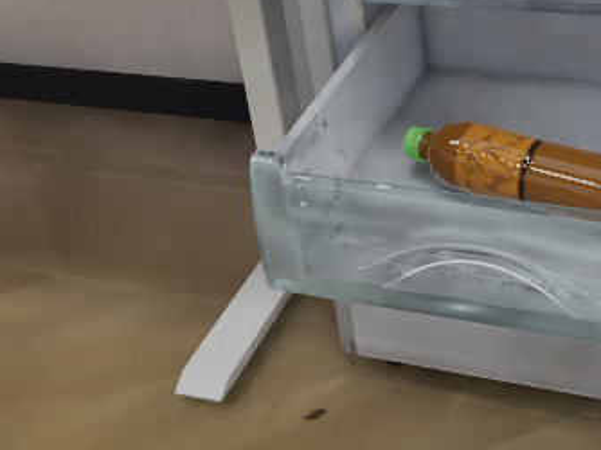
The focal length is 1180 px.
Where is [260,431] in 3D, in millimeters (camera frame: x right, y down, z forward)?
(-44, 229, 1329)

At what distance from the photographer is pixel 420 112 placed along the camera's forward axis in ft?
3.91

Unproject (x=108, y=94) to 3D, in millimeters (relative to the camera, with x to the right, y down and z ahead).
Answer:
(-321, -219, 1997)

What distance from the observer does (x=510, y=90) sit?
47.26 inches

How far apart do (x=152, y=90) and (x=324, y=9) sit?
2.911 feet

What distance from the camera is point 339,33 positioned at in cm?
112.1

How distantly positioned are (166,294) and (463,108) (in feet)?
1.80

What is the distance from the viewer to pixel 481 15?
119.5 cm

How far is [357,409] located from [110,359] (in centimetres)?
33.0

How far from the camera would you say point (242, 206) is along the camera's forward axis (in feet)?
5.61

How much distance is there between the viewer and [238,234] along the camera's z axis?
165.2 centimetres

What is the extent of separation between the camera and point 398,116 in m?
1.19

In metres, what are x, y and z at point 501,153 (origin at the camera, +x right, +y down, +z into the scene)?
(0.173, -0.061, 1.008)

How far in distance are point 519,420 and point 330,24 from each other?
1.586 ft

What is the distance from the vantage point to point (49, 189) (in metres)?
1.83

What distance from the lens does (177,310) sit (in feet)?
5.03

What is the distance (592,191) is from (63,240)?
3.096ft

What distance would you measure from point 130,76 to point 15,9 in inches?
8.98
